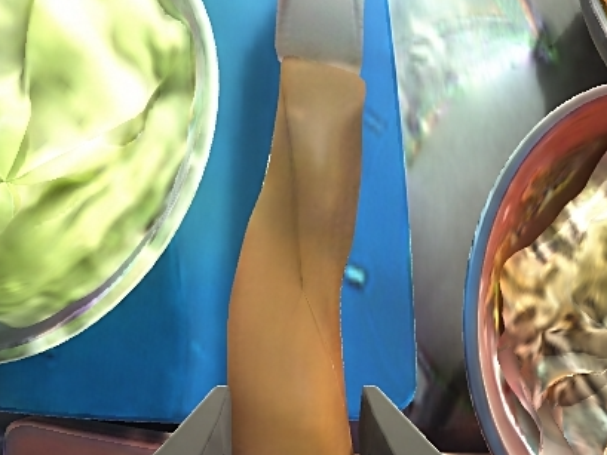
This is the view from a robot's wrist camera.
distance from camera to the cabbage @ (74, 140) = 14.4cm
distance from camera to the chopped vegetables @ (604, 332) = 19.2cm
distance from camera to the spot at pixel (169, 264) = 20.9cm
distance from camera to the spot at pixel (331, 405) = 10.8cm
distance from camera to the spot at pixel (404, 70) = 24.9cm
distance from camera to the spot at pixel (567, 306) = 19.3cm
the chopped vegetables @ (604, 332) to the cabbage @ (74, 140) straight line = 20.2cm
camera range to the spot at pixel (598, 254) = 18.8cm
